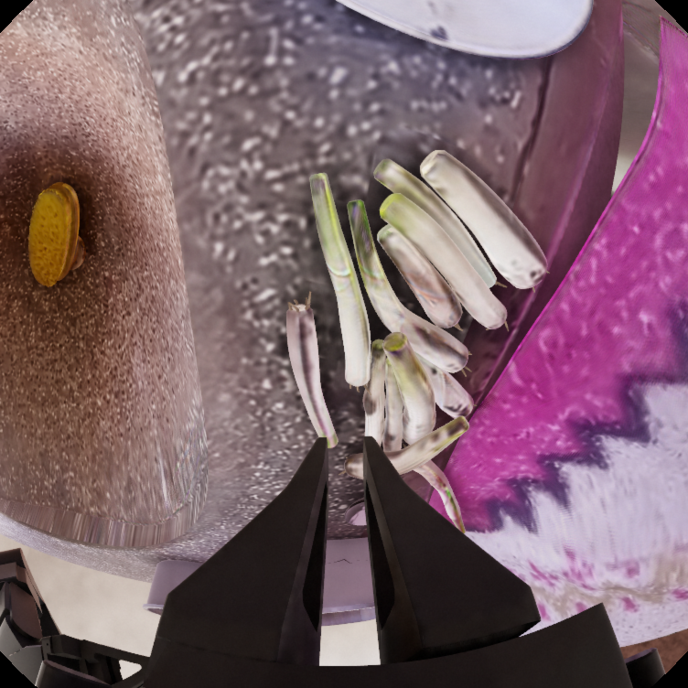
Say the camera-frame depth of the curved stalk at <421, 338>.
10.6 cm
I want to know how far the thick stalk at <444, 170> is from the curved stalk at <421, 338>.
5.5 cm
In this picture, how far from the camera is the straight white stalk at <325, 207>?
8.1 cm
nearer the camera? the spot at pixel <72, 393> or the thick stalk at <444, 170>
the thick stalk at <444, 170>
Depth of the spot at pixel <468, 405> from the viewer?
13.0 cm
